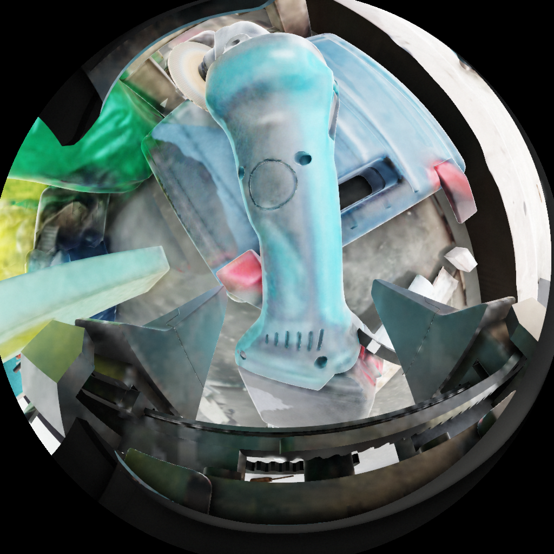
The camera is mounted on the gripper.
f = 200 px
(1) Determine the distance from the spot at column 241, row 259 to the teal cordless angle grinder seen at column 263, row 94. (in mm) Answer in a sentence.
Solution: I'd say 102 mm.
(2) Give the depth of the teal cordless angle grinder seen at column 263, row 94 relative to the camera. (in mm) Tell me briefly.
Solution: Depth: 73 mm.
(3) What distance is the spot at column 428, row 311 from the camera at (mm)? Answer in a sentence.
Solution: I'd estimate 62 mm.
